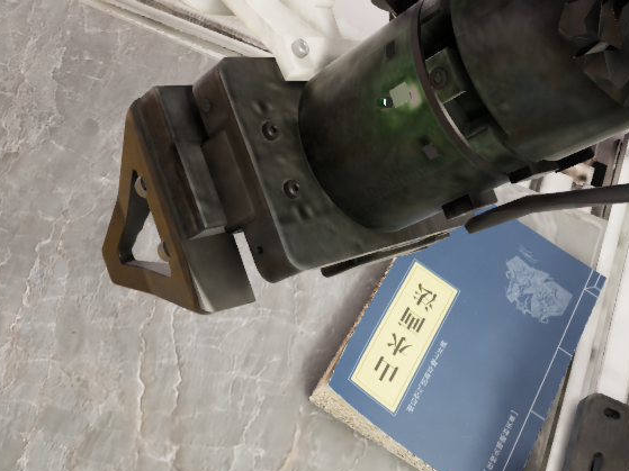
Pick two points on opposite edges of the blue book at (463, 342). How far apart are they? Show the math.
True size ≈ 13.1 cm
Edge pixels: (374, 289), (554, 397)
Apparent size = sqrt((554 - 374)^2 + (397 - 289)^2) = 210 px
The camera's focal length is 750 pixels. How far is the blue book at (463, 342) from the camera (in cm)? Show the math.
Depth = focal length * true size / apparent size = 750 * 13.1 / 210 = 46.8 cm
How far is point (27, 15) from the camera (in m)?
0.556
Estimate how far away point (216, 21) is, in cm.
63.0
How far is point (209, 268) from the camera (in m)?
0.224
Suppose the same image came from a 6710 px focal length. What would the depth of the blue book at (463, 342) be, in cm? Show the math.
Depth = focal length * true size / apparent size = 6710 * 13.1 / 210 = 418.6 cm
